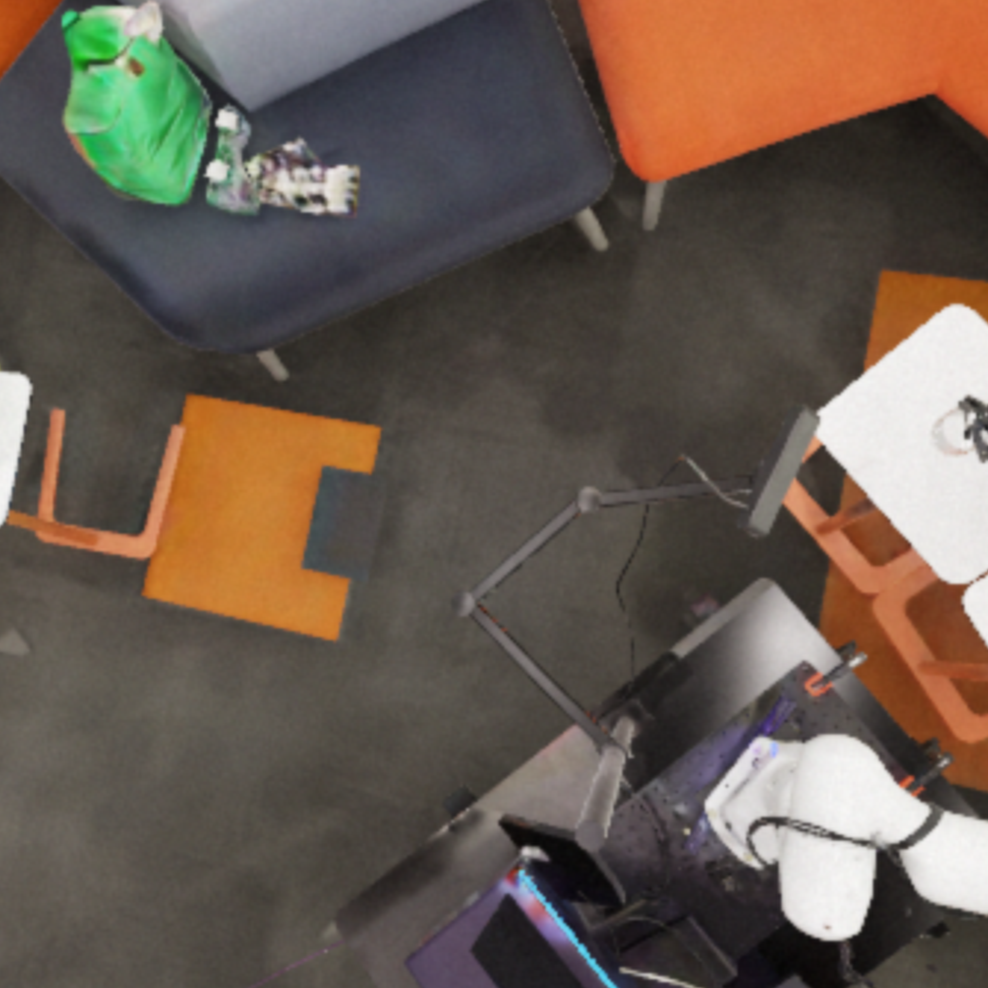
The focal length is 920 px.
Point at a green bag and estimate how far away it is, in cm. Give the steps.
Position in the image: (148, 157)
Edges: (135, 9), (141, 200)
Size in pixels = sqrt((141 - 135)**2 + (200 - 9)**2) = 191 px
True size ~ 41.6 cm
Distance = focal length * true size / size in pixels = 920 * 41.6 / 191 = 200.4 cm
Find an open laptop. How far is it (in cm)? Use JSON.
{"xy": [488, 957], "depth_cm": 128.6}
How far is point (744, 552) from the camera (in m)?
2.32
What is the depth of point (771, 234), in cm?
239.1
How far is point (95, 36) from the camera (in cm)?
193.0
